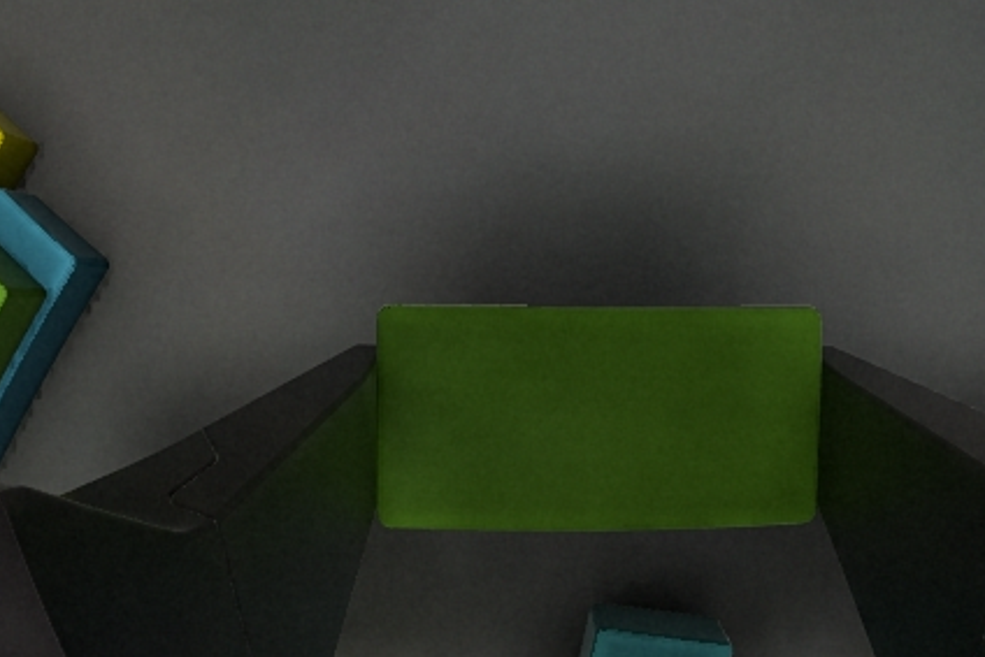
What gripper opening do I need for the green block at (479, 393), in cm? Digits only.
2.8
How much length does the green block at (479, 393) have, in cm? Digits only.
5.5
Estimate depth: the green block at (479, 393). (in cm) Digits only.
9.8
